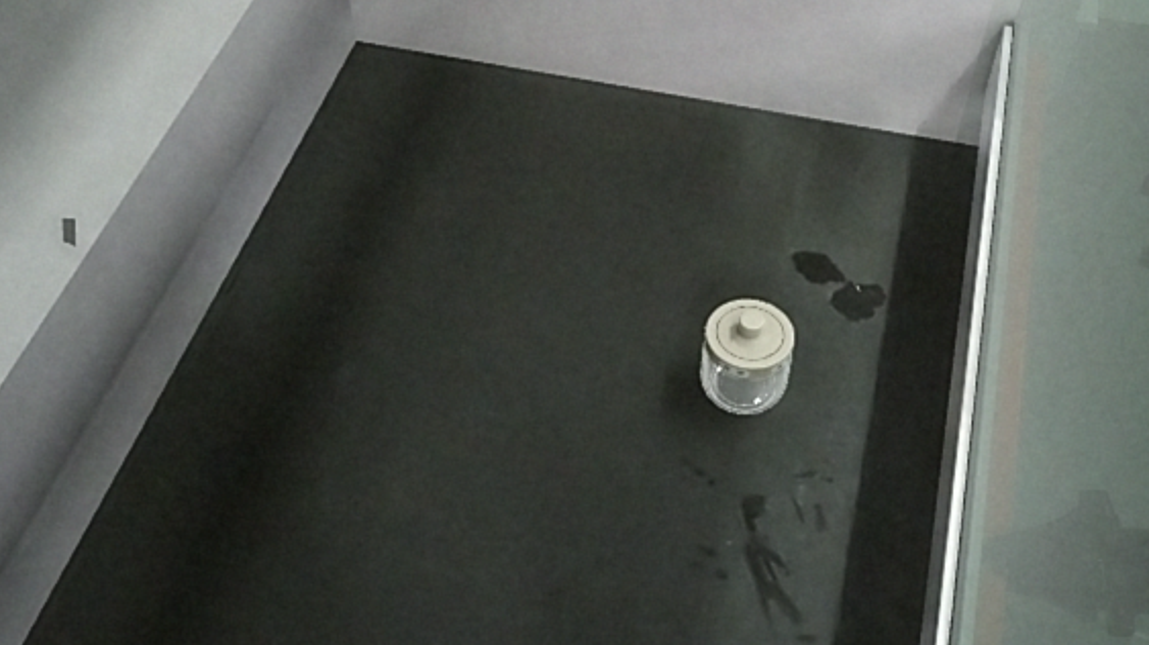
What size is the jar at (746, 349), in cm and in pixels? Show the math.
True span ≈ 10.5 cm
Edge pixels: (738, 413), (754, 300)
Apparent span = √((754 − 738)² + (413 − 300)²) = 114 px
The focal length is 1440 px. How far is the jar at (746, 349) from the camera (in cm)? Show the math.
Depth = focal length × true span ÷ apparent span = 1440 × 10.5 ÷ 114 = 132.6 cm
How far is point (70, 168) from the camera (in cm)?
102.7
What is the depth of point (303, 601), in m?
1.21
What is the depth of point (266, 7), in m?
1.42
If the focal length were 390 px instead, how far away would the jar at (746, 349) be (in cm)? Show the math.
Depth = focal length × true span ÷ apparent span = 390 × 10.5 ÷ 114 = 35.9 cm
